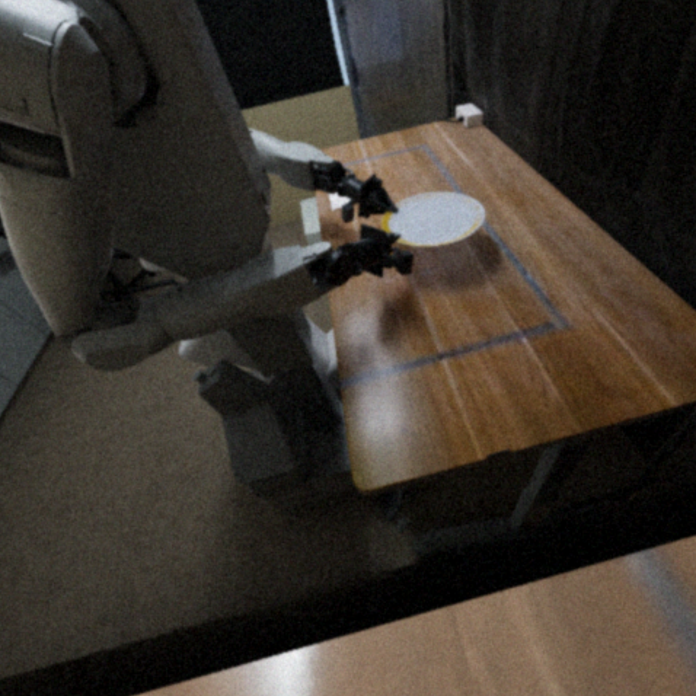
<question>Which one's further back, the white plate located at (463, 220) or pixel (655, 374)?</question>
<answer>the white plate located at (463, 220)</answer>
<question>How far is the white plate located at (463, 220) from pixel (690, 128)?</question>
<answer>~45.4 centimeters</answer>
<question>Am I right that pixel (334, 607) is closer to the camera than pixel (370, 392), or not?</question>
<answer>no</answer>
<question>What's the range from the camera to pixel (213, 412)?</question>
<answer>~191.6 centimeters</answer>
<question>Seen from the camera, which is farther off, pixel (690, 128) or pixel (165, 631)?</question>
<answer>pixel (165, 631)</answer>
